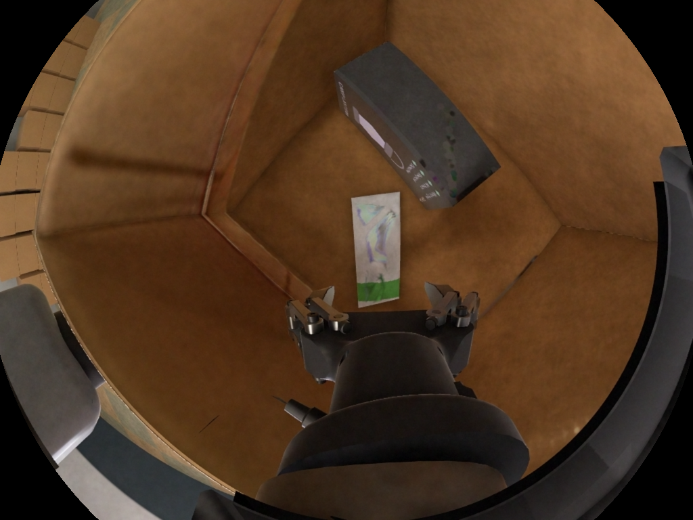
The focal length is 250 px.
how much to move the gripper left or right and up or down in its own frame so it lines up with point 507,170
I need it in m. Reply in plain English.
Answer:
The in-plane displacement from the gripper axis to point 507,170 amounts to 0.191 metres right and 0.139 metres up.
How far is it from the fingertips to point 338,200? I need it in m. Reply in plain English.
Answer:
From the end effector fingertips to point 338,200 it is 0.137 metres.
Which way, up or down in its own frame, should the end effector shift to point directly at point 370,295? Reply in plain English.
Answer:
In the tool frame, pointing straight at point 370,295 requires the gripper to move down.
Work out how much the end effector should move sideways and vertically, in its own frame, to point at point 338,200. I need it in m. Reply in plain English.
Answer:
To line the gripper up with point 338,200 in its own frame, it should move 0.051 metres left and 0.085 metres up.
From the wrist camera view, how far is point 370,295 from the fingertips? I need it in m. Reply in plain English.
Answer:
The gap between the jaw tips and point 370,295 is about 0.081 metres.
